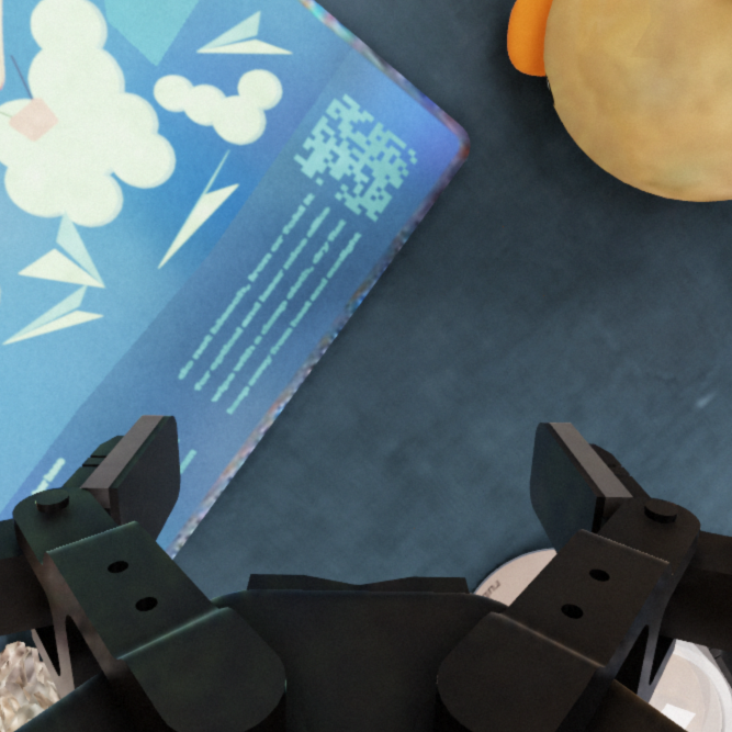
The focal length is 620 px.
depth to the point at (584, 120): 17.8 cm
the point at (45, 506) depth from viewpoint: 9.9 cm
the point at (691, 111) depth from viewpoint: 15.4 cm
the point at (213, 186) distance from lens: 21.0 cm
